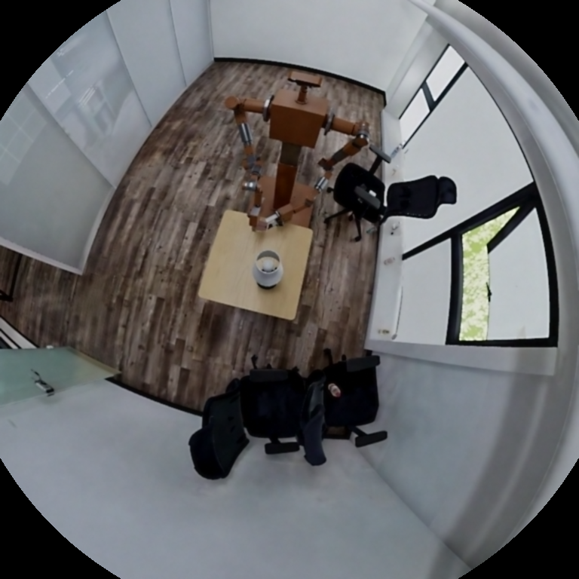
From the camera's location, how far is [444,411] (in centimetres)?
94.4

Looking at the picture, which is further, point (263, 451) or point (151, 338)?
point (151, 338)

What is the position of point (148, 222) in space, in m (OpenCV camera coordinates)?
(-1.510, -0.725, 2.090)

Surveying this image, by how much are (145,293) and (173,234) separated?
25.71 inches

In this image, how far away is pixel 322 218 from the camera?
2310 mm

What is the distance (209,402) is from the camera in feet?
3.30

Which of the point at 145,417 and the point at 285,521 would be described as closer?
the point at 285,521

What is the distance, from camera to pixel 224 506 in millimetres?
747

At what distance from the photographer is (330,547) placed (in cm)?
54.0

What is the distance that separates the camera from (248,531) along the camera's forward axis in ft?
1.99

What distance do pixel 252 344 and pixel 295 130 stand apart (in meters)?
1.71

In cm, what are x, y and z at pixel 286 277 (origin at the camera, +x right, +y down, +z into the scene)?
(-1.6, -7.6, 141.8)

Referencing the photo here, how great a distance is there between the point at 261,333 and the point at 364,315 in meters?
1.01

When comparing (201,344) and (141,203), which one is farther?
(141,203)

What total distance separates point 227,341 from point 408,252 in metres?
1.99

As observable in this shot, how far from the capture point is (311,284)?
7.161ft

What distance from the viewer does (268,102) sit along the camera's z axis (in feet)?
2.93

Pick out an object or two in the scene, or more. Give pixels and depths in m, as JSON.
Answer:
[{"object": "table lamp", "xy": [271, 274], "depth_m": 1.044}, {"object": "black office chair", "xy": [425, 188], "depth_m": 1.632}, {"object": "door", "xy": [72, 377], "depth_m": 1.185}]
